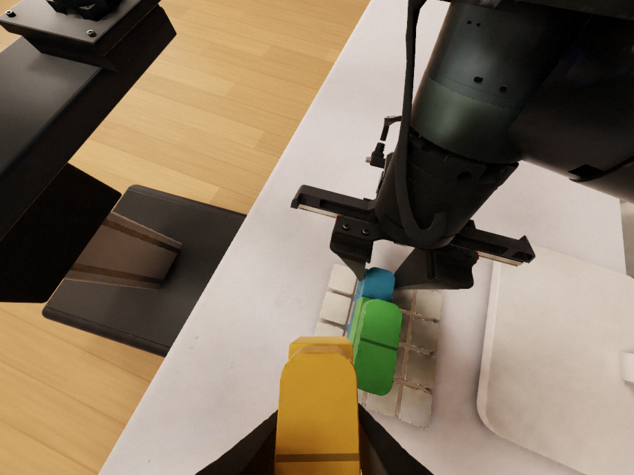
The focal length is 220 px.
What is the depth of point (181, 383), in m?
0.223
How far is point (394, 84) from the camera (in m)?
0.382
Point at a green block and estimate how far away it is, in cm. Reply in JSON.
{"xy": [368, 330], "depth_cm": 15.4}
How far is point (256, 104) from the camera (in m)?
1.361
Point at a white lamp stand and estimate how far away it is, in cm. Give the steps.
Position in the image: (579, 356)
Endpoints: (552, 459), (614, 271)
Size in pixels = √((614 - 552)² + (459 - 271)²) = 198 px
True size ≈ 21.7 cm
Distance from the camera = focal length × true size / size in pixels = 220 × 21.7 / 198 = 24.1 cm
